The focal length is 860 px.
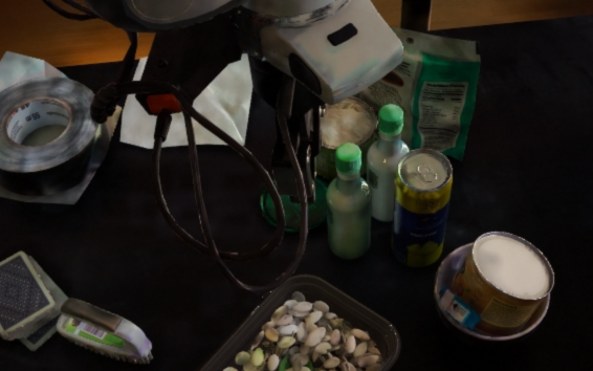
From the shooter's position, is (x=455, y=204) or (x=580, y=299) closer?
(x=580, y=299)

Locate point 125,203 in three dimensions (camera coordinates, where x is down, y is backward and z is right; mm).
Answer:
(22, -1028, -205)

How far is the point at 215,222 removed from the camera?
100.4 centimetres

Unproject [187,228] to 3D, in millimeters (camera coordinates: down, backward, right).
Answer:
(51, -1001, -127)

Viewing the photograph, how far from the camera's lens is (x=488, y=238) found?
2.814 feet

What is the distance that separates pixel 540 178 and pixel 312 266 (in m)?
0.294

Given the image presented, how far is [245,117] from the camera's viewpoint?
108.9 cm

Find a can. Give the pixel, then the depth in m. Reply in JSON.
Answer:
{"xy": [424, 232], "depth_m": 0.889}

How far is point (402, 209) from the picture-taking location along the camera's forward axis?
2.862 feet

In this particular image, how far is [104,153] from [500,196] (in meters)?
0.484

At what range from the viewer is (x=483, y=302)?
82.2 cm

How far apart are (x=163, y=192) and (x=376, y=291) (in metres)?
0.287

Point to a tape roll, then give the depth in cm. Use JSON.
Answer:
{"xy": [75, 99], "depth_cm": 106.8}

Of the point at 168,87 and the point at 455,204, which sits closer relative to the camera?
the point at 168,87

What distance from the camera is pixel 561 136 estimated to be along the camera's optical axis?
1.052 m

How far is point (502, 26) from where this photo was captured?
3.854ft

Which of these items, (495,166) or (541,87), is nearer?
(495,166)

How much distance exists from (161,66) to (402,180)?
32.6cm

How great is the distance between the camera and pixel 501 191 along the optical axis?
1007 mm
